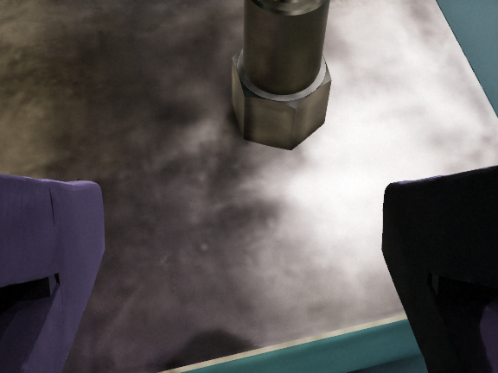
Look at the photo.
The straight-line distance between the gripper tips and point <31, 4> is 9.6 centimeters.
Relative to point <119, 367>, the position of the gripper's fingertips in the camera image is higher.
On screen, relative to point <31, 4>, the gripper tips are lower.
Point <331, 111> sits 5.9 centimeters from the gripper's fingertips.
